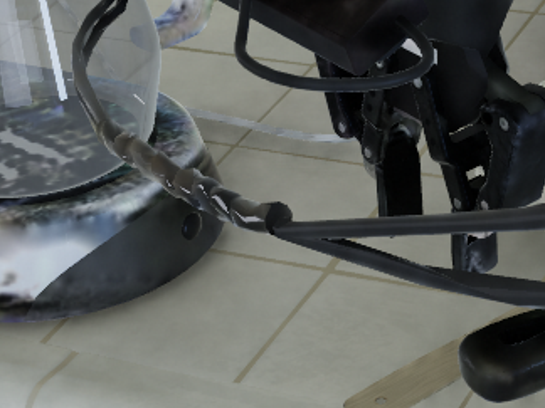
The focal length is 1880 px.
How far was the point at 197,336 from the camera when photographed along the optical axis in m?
0.954

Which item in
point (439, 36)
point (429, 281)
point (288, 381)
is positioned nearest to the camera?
point (429, 281)

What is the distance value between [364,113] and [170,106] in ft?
0.847

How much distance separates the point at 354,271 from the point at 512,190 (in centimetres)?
23.0

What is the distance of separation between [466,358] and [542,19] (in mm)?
593

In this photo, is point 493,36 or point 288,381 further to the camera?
point 288,381

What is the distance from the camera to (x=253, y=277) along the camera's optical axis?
0.997 m

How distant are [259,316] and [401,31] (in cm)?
31.5

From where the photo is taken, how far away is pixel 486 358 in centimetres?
67.9

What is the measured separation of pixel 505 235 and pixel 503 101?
259mm

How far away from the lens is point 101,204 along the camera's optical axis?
97.5cm

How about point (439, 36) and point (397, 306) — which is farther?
point (397, 306)

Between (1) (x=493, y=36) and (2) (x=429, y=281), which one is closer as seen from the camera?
(2) (x=429, y=281)

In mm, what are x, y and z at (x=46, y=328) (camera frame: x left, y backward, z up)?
(117, -974, -64)

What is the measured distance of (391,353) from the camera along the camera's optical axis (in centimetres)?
92.4

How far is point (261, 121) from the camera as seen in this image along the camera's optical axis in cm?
115.1

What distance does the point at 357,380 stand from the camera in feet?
2.977

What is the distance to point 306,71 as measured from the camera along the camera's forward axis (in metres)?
1.206

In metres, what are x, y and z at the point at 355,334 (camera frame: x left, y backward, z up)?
(-0.042, -0.941, -0.066)

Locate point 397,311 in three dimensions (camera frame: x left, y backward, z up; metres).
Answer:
(-0.064, -0.956, -0.055)

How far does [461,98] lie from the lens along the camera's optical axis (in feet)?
2.542

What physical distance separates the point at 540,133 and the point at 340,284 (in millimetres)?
246

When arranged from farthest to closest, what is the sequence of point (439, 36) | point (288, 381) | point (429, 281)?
point (288, 381), point (439, 36), point (429, 281)
